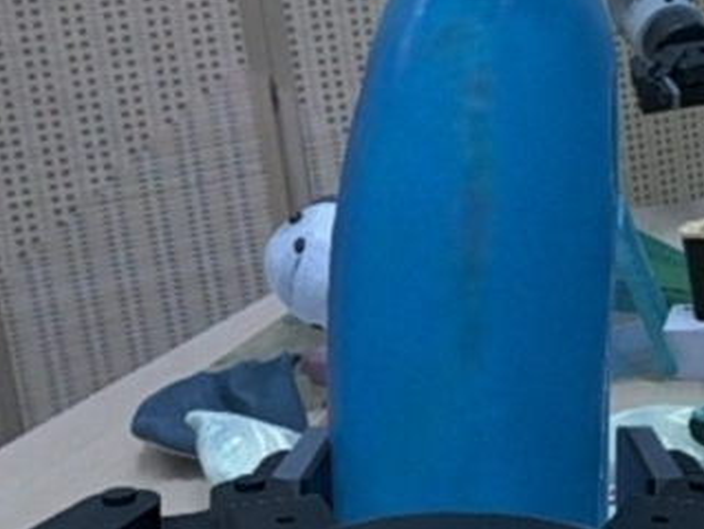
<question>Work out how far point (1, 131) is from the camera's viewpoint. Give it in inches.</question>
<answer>60.2 in</answer>
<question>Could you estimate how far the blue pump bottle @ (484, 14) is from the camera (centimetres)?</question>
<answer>16.5 cm</answer>
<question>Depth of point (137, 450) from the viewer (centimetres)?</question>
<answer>69.7 cm</answer>
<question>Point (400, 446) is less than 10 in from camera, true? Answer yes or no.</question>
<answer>yes</answer>
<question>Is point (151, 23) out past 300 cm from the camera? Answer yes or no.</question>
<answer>no</answer>
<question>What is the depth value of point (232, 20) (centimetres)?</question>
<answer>150.5 cm</answer>
